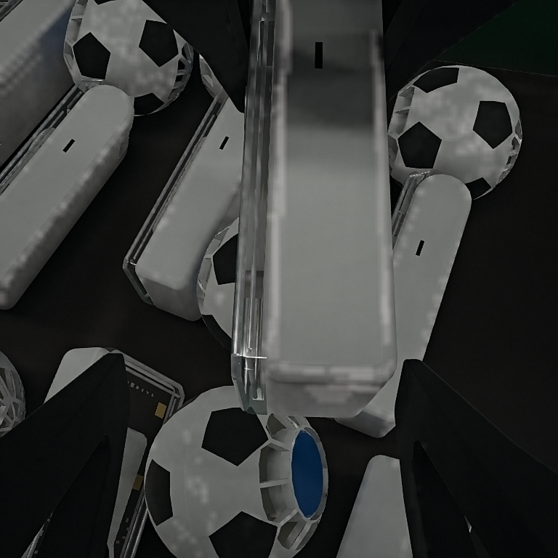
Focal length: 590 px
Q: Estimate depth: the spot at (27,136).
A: 0.31 metres
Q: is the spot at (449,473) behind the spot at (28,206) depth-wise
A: No
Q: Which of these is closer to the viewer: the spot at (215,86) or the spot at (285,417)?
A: The spot at (285,417)
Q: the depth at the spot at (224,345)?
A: 0.23 metres
